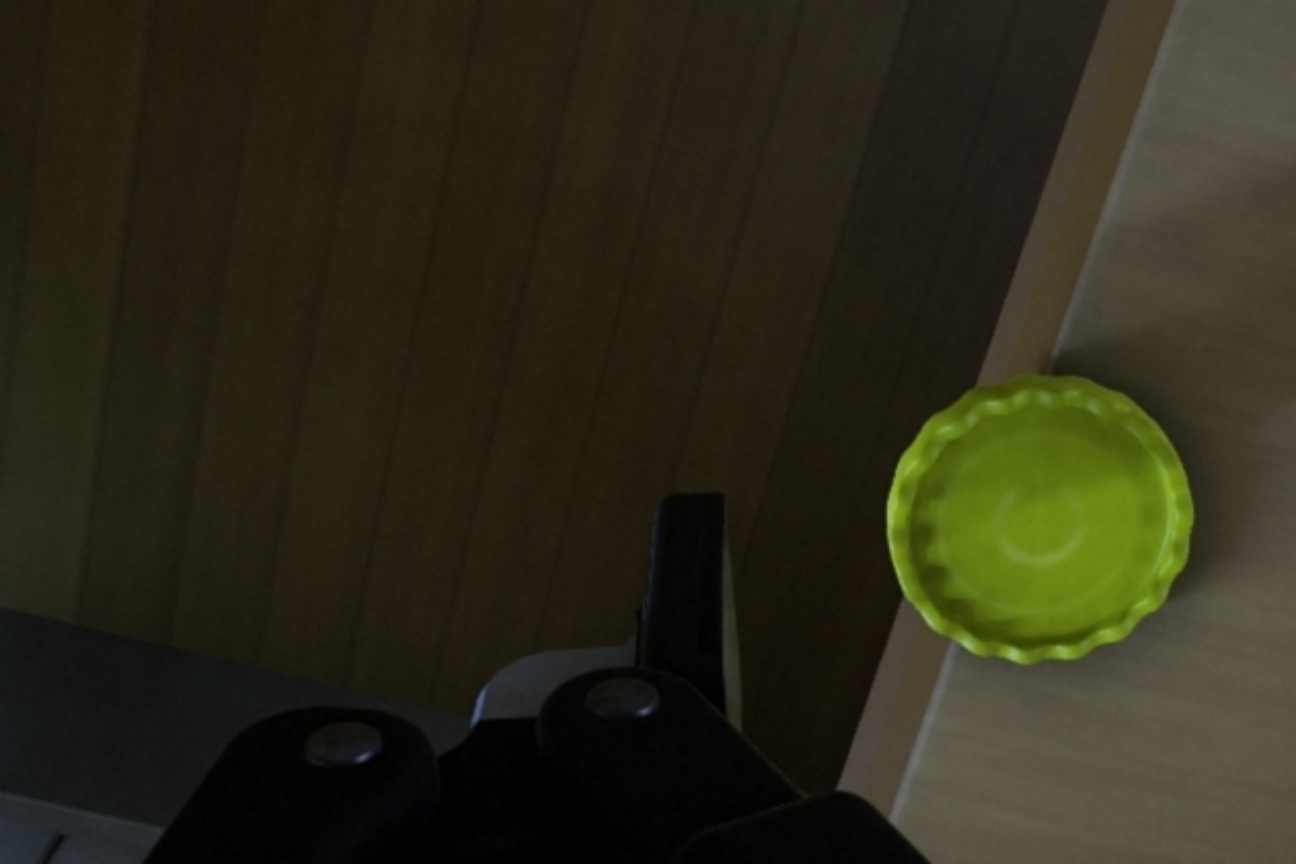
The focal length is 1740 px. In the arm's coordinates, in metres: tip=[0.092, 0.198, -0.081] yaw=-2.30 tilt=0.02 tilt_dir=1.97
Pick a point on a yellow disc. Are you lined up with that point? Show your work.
Yellow disc: pixel (1030, 540)
Where the gripper would land: (1043, 507)
Error right in the image ≈ -0.001 m
Error up in the image ≈ -0.003 m
Image right, in the arm's axes = (cos(yaw), sin(yaw)) = (cos(-2.30), sin(-2.30)) = (-0.666, -0.746)
Image up, in the arm's axes = (-sin(yaw), cos(yaw)) = (0.746, -0.666)
Move = error right × image right + error up × image up = -0.001 × (-0.666, -0.746) + (-0.003) × (0.746, -0.666) = (-0.002, 0.003) m
New position = tip + move = (0.092, 0.198) + (-0.002, 0.003) = (0.090, 0.201) m
Distance to move = √((-0.002)² + 0.003²) = 0.004 m
Lined up (within 0.02 m)? 0.004 < 0.02, so yes
